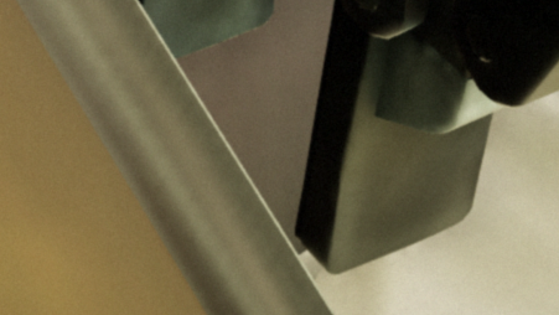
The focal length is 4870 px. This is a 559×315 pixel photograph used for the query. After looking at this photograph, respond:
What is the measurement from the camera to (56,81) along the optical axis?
0.28 metres

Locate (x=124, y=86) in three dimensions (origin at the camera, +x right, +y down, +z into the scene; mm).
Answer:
(-9, -4, 281)

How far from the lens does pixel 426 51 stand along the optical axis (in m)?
0.52

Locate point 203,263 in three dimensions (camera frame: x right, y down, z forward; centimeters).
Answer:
(-0.4, 0.6, 27.1)

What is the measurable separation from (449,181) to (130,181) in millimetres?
277

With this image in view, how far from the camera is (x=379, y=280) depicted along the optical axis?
0.59 metres

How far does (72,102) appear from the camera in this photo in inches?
11.01

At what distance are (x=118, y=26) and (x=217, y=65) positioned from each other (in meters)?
0.34

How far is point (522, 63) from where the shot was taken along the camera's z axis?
49.8 centimetres

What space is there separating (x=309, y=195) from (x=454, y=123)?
0.03m

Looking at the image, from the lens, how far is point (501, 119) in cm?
60.2

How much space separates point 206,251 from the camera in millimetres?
272

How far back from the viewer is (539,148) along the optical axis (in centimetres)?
59.8

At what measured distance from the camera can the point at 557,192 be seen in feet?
1.95

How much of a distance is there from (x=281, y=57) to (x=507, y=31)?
12.5 cm

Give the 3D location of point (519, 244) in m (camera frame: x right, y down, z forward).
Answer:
(0.029, 0.011, 0.590)
